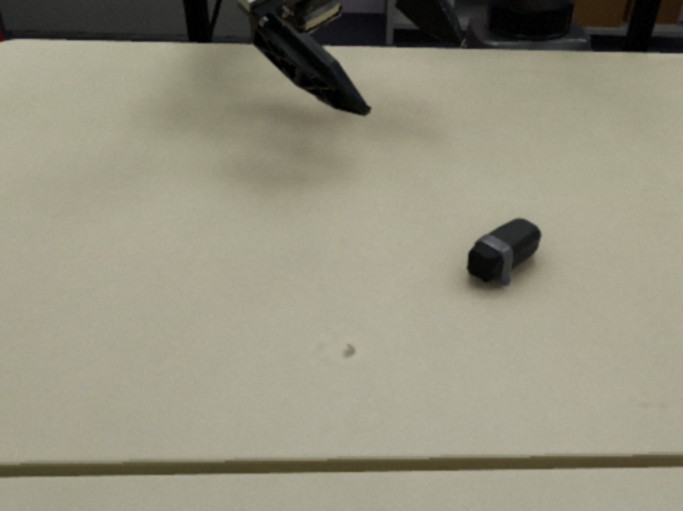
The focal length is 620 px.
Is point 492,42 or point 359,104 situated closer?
point 359,104

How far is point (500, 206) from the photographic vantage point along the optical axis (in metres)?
0.318

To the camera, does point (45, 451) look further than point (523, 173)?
No

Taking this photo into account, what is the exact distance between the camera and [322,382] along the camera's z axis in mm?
228

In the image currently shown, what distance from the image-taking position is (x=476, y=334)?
0.246 m

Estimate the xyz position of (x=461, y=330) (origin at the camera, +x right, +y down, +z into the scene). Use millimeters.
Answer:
(49, 30, 248)

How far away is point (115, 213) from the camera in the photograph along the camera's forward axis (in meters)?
0.313

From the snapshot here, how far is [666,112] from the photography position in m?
0.410

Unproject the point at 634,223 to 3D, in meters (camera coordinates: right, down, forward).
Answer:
(0.150, -0.016, 0.306)

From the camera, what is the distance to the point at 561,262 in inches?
11.07

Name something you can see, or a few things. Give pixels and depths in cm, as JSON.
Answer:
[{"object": "small black block", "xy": [509, 248], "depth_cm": 26.2}]

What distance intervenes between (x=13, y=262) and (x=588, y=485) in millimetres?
248

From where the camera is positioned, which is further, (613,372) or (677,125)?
(677,125)

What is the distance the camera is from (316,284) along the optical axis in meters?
0.270

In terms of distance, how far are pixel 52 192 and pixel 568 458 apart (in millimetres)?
275

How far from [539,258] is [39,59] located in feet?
1.331

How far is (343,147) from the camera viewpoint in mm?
368

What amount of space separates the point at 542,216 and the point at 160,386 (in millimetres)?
198
